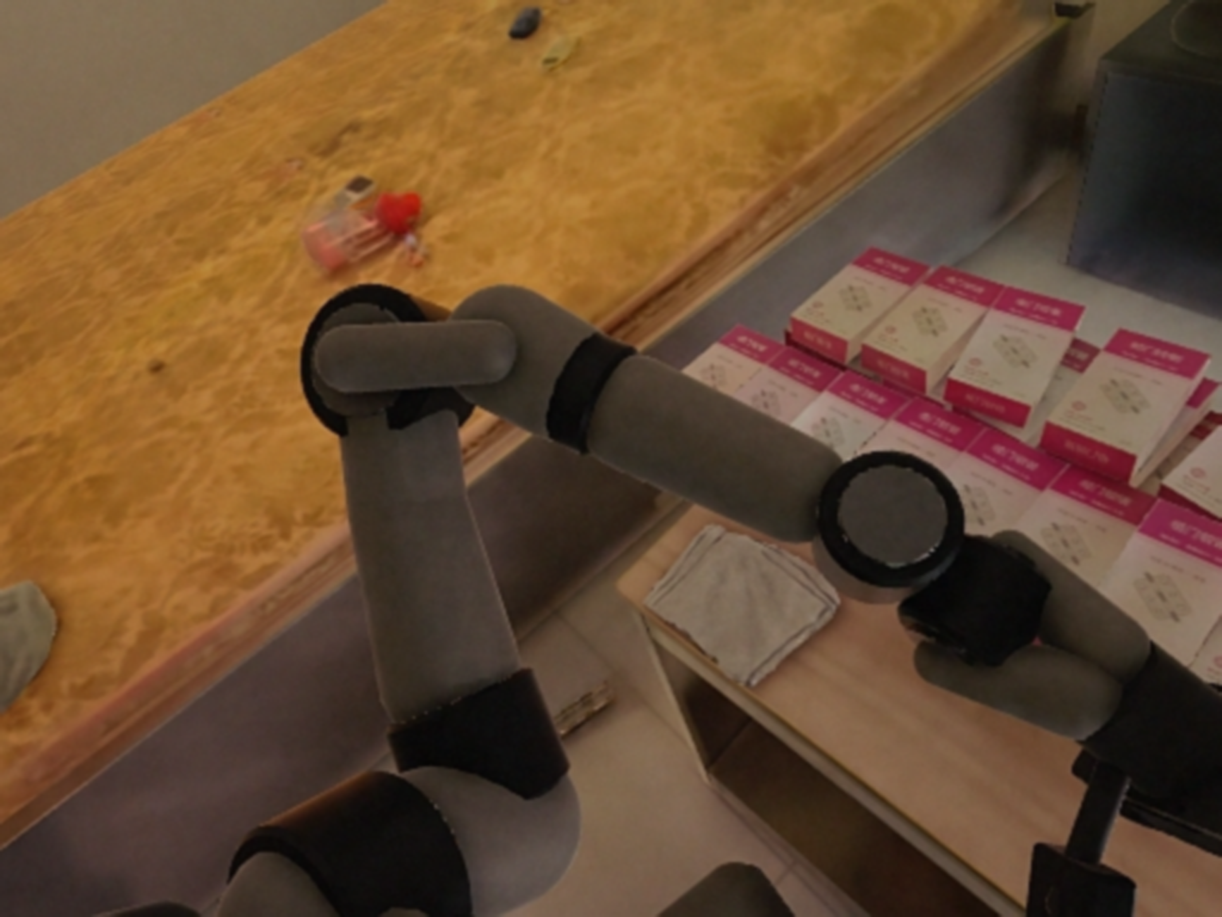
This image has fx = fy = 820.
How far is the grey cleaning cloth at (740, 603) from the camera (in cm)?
73.7
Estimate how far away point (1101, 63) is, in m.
1.306
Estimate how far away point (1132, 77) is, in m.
1.287
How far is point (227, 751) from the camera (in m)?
1.050
